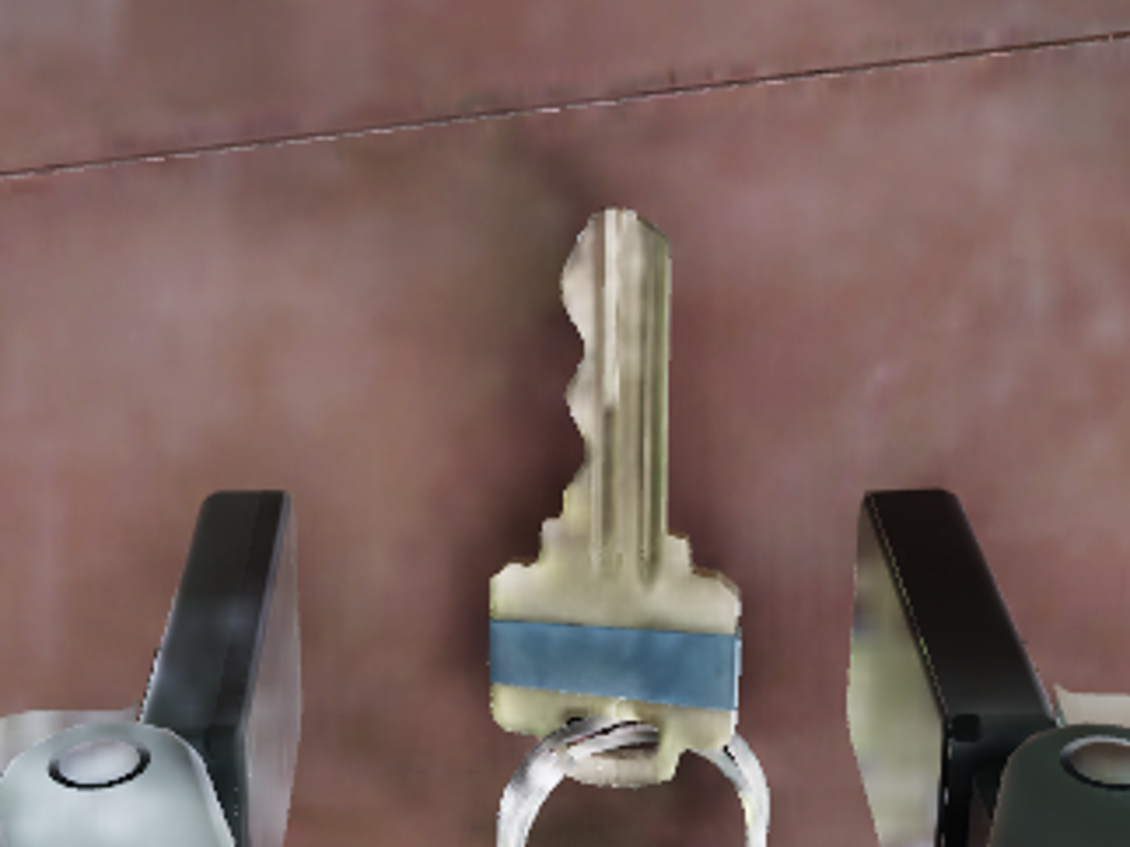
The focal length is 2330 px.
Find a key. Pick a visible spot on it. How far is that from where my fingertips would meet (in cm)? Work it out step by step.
Where the fingertips would meet: at (579, 588), depth ≈ 18.2 cm
Key: at (634, 624), depth ≈ 19.5 cm
Forward = object depth − fingertip depth = 19.5 − 18.2 = 1.3 cm
Right of the fingertips ≈ 0.5 cm
Down from the fingertips ≈ 0.3 cm
Distance = √(forward² + right² + down²) = √(1.3² + 0.5² + 0.3²) = 1.4 cm
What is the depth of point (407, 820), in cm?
21.0
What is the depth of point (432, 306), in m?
0.188
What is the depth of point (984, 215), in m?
0.184
